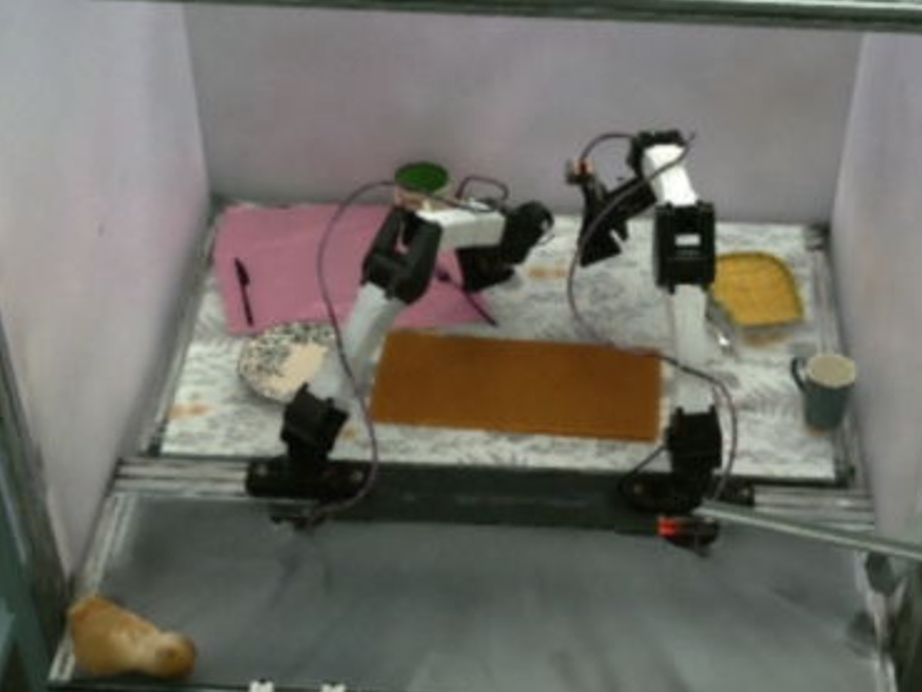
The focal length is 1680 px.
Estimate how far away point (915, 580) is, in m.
2.340
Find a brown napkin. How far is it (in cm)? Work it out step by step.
Pixel: (480, 378)
Edges: (375, 375), (659, 397)
Apparent span = √((659 − 375)² + (397 − 375)²) = 285 px
Actual span ≈ 48.7 cm
Depth = focal length × actual span / apparent span = 1680 × 48.7 / 285 = 287.1 cm
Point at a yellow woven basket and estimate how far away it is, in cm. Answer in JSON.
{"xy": [773, 296], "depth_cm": 306.1}
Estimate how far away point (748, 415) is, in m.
2.832
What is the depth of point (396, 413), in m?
2.806
